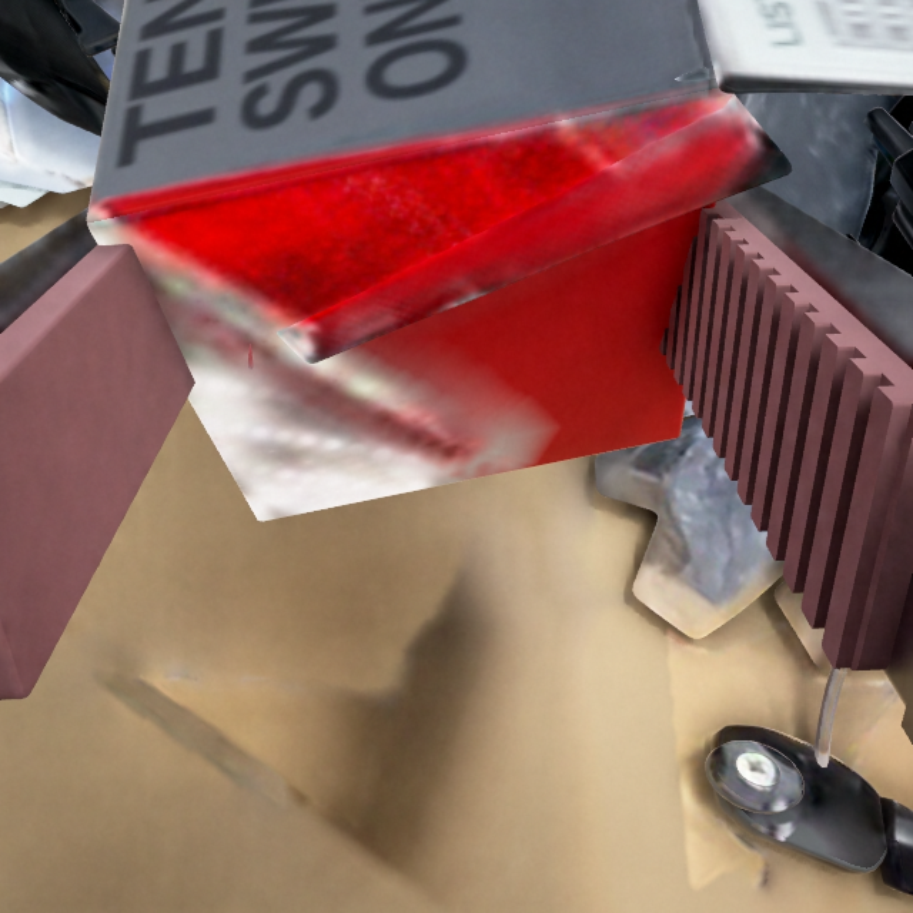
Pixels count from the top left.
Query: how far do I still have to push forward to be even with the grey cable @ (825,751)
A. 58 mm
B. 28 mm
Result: A. 58 mm
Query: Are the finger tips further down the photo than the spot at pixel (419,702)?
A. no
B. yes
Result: A. no
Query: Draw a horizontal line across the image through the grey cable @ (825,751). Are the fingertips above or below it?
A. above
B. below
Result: A. above
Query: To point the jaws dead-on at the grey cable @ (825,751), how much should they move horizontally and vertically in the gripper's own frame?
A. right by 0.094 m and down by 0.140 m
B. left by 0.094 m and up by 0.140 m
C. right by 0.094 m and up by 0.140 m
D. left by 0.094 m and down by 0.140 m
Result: A. right by 0.094 m and down by 0.140 m
